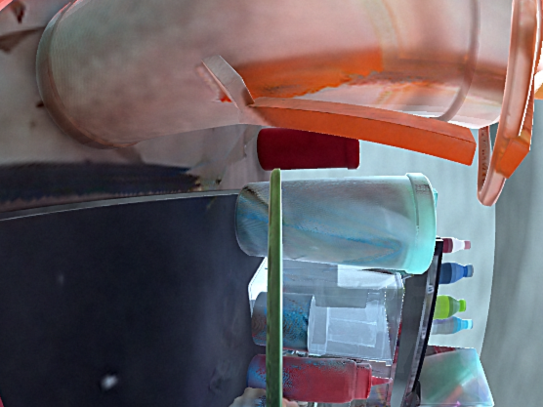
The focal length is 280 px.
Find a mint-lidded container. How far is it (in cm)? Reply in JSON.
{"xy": [336, 225], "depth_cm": 29.3}
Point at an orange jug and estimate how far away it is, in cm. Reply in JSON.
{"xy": [437, 2], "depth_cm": 6.9}
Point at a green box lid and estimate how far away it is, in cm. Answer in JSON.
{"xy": [273, 332], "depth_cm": 10.6}
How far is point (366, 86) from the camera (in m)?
0.11
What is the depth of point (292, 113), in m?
0.10
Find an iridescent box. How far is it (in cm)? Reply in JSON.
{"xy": [453, 378], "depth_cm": 49.8}
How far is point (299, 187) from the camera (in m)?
0.32
